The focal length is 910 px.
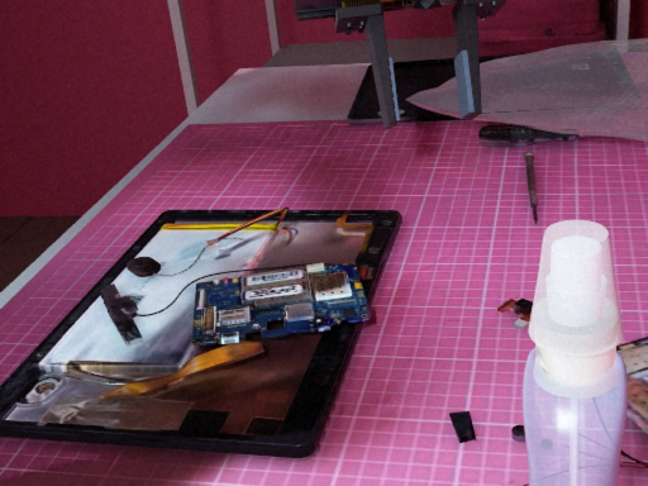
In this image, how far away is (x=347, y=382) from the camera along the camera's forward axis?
44.3 centimetres

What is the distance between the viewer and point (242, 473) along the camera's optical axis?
1.285 feet

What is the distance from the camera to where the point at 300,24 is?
2.233m

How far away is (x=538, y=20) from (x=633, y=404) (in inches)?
36.43

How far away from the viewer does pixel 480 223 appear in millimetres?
585

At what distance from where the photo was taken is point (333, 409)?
42.5 centimetres

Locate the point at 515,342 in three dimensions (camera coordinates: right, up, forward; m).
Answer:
(0.096, -0.050, 0.459)

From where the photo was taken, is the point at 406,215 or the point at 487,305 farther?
the point at 406,215

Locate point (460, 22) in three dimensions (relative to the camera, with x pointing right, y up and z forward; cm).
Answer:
(8.4, 13.6, 56.3)

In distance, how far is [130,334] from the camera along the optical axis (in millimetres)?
483

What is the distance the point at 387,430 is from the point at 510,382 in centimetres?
6.6

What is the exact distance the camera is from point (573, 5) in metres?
1.214

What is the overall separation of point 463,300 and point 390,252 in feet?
0.233

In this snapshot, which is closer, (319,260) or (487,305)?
(487,305)

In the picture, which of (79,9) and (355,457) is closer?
(355,457)

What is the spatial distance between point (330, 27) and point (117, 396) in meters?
1.877

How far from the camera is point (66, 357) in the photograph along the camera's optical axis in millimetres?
475
